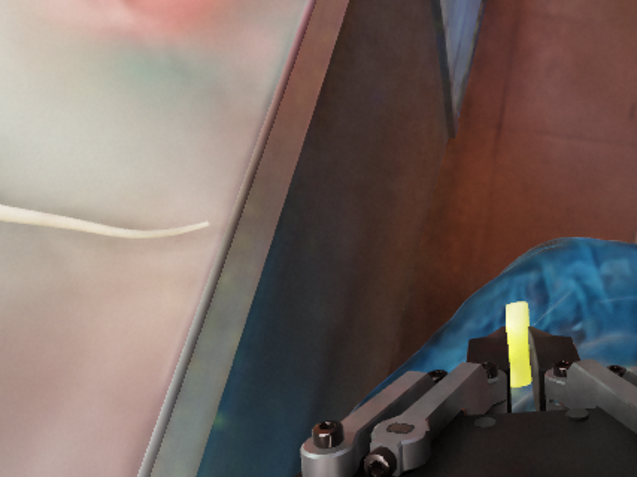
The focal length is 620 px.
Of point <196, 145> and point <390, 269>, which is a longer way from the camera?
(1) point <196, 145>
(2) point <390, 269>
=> 2
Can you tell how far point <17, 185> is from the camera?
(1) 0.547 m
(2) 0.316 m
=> 2
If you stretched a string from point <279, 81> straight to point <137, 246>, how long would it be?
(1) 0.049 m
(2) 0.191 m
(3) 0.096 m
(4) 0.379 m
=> 3
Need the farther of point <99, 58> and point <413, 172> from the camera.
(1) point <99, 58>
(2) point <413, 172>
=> 2
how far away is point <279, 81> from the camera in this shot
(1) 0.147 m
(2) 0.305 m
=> 2
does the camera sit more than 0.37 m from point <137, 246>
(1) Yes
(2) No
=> 2
